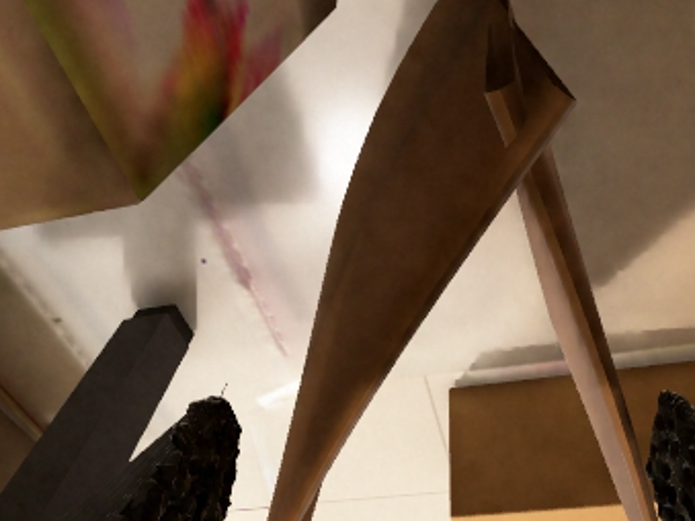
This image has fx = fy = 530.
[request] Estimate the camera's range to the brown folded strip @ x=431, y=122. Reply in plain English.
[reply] The estimated depth of the brown folded strip @ x=431, y=122 from the camera is 4.7 inches.
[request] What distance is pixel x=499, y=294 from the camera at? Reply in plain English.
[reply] Pixel x=499, y=294 has a depth from the camera of 17.4 inches.
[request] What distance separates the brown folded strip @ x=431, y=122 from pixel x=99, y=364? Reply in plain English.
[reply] The distance separating the brown folded strip @ x=431, y=122 and pixel x=99, y=364 is roughly 16.2 inches.
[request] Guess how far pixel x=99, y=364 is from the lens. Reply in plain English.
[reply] Pixel x=99, y=364 is at a depth of 17.8 inches.
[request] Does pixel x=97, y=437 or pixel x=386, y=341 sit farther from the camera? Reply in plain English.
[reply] Of pixel x=97, y=437 and pixel x=386, y=341, the more remote from the camera is pixel x=97, y=437.
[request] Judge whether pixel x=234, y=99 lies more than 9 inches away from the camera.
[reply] no
